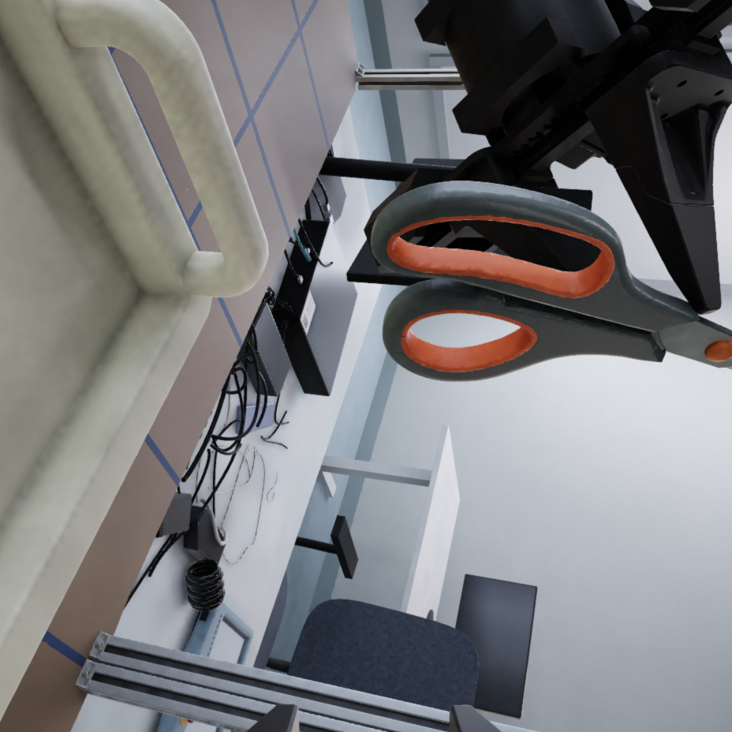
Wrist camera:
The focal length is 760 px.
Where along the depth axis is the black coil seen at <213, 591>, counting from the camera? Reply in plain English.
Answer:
Looks like 120.5 cm.
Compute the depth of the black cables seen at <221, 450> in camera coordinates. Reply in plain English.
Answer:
Close to 111.1 cm.
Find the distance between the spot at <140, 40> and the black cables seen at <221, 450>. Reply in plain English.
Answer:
Somewhere around 88.3 cm.
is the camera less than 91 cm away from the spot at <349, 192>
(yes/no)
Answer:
No
